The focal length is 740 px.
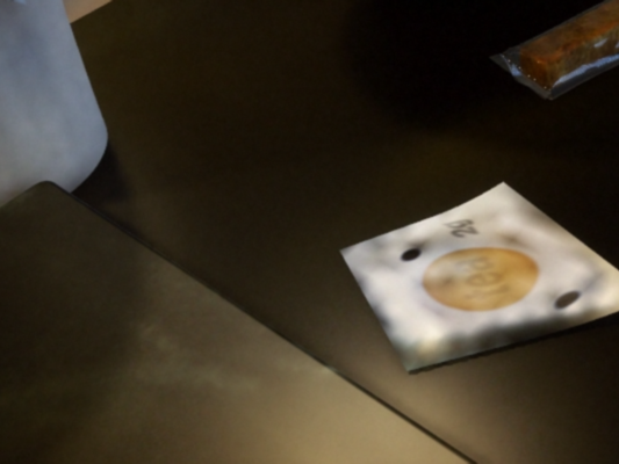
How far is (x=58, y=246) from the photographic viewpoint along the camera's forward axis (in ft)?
1.153

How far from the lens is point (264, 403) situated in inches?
10.05

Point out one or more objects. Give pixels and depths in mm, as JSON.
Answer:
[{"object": "small white packet", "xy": [509, 280], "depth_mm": 296}, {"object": "brown wrapped snack bar", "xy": [578, 51], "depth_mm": 376}]

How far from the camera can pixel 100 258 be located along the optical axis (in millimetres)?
337

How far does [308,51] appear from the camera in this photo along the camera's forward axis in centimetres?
48.6

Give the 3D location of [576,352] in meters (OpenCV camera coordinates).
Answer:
(0.098, 0.044, 0.268)

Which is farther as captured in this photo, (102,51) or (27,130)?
(102,51)

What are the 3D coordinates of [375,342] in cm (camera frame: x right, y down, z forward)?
(2.6, 4.4, 29.4)

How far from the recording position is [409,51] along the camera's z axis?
45.5 cm

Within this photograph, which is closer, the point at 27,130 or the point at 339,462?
the point at 339,462

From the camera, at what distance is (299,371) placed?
10.30 inches

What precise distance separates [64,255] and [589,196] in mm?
241

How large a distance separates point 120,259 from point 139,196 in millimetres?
83

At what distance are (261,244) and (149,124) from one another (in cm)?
15.3

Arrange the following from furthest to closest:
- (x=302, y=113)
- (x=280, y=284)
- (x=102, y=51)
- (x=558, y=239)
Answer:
(x=102, y=51), (x=302, y=113), (x=280, y=284), (x=558, y=239)

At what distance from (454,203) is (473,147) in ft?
0.140

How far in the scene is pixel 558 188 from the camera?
33.3cm

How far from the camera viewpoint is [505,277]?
0.975 feet
